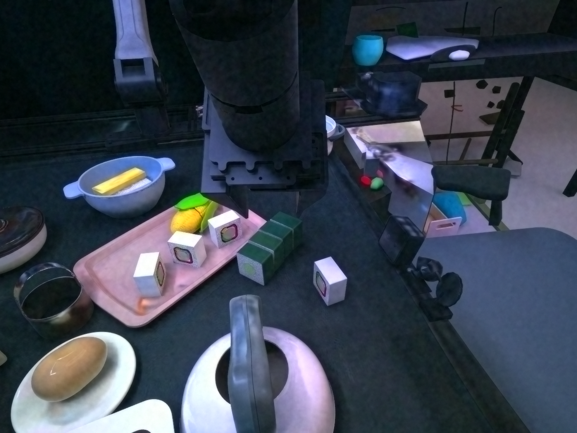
Input: When you look at this picture and think about how far things are from the camera, which would you say is nearer, point 372,225 or point 269,52?
Output: It's point 269,52.
Input: Along the viewing direction, how far away is the blue grey pot at 158,167?
Output: Roughly 53.7 centimeters from the viewpoint.
Input: Under 50 centimeters from the camera, the white block at 194,246?
Output: yes
Input: So how far away from us is point 18,174 in this picture?
Output: The camera is 61.1 centimeters from point 18,174.
Input: Is point 353,272 further back in the scene than point 362,372?
Output: yes
Input: Find the distance between the blue grey pot at 158,167 and the white block at 194,246.
Output: Roughly 20.5 centimeters in a straight line.
Input: Point 328,138 or point 64,279: which one is farther away from the camera?
Output: Point 328,138 is further.
Input: Quick check: how far is point 362,372 from point 353,272?
Output: About 12.6 centimeters apart.
